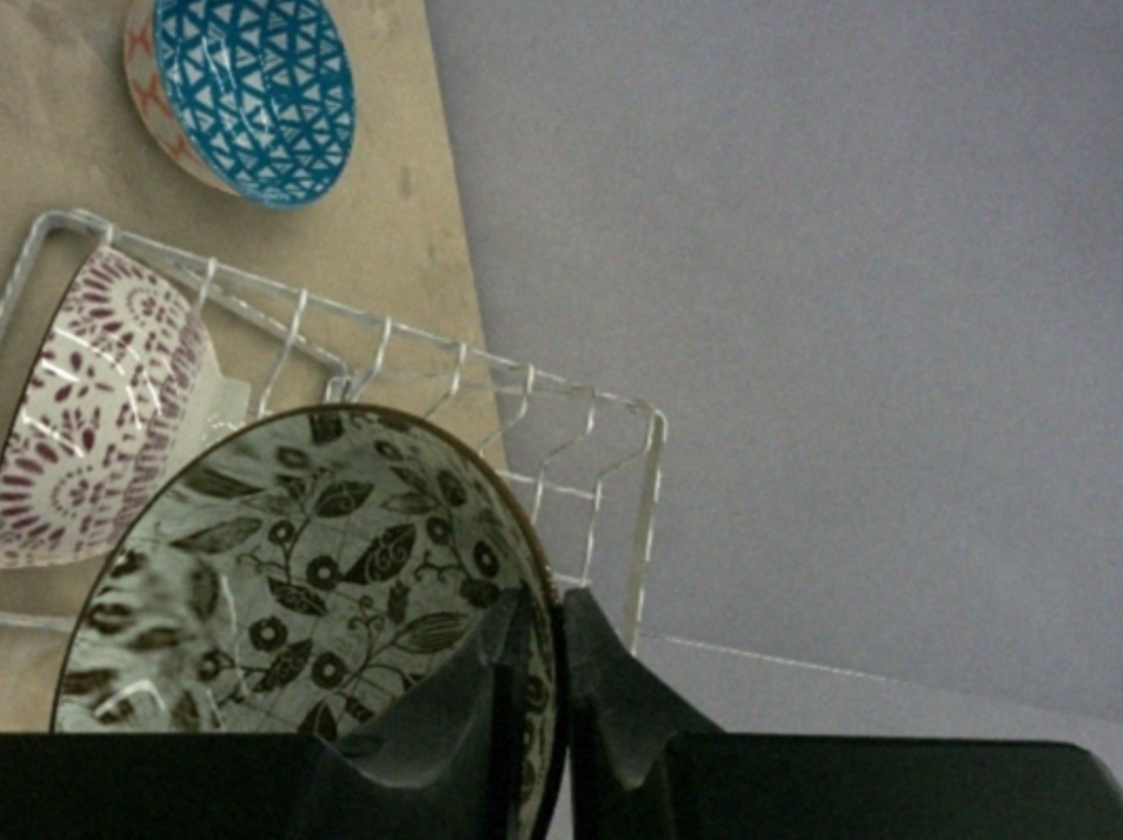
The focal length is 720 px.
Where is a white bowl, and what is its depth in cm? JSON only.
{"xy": [64, 476], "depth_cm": 21.2}
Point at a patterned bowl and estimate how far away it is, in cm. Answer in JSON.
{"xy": [220, 112], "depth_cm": 36.4}
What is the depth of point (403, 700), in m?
0.088
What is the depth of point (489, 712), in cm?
9.6
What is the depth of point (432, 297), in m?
0.563
